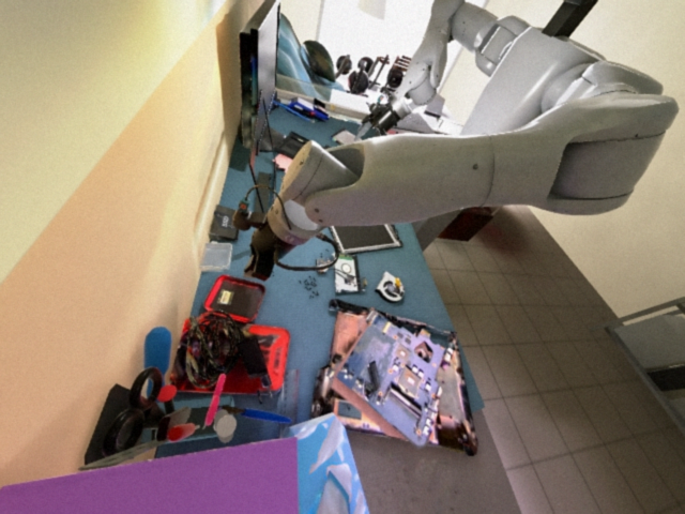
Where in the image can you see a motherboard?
(379, 374)

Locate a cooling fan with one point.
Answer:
(394, 290)

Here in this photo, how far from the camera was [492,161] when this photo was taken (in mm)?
252

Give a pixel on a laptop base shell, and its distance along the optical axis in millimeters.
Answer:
(362, 422), 424 millimeters

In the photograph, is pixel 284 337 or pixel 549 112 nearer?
pixel 549 112

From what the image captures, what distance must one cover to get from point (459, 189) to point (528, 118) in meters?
0.456

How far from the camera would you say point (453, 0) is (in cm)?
75.2

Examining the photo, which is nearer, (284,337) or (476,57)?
(284,337)

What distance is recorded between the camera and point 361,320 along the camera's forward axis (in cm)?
54.9

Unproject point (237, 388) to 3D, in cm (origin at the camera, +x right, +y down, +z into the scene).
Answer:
(-17.2, 21.4, 39.4)

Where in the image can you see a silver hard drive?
[349, 266]

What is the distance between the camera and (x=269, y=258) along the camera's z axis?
40.6 cm

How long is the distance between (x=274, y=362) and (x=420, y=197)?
370 millimetres

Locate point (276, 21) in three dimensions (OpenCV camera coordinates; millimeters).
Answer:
(-212, -756, 777)

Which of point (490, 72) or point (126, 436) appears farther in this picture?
point (490, 72)

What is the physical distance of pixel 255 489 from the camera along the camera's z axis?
0.151 metres

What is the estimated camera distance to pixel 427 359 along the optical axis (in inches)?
21.26

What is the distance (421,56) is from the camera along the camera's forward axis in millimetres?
734

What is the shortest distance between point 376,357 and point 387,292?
0.564 feet

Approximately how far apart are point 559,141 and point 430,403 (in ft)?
1.505

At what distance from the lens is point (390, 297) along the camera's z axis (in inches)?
23.88
